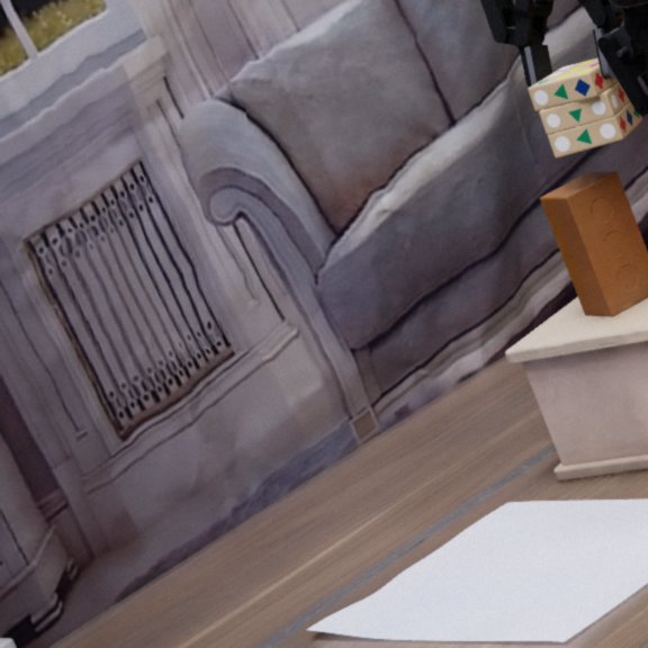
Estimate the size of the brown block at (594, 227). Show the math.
Physical size: about 10.6 cm
Edge pixels: (576, 179), (626, 309)
Size in the image = sqrt((626 - 576)^2 + (309 - 179)^2) = 139 px
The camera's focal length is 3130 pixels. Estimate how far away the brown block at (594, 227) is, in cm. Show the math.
Distance from the camera = focal length * physical size / size in the image = 3130 * 10.6 / 139 = 238.7 cm
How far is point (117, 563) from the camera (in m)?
2.568
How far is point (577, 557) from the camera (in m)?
2.223
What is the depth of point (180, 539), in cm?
260.9
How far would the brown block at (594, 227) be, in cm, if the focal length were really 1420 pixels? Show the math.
Distance from the camera = focal length * physical size / size in the image = 1420 * 10.6 / 139 = 108.3 cm
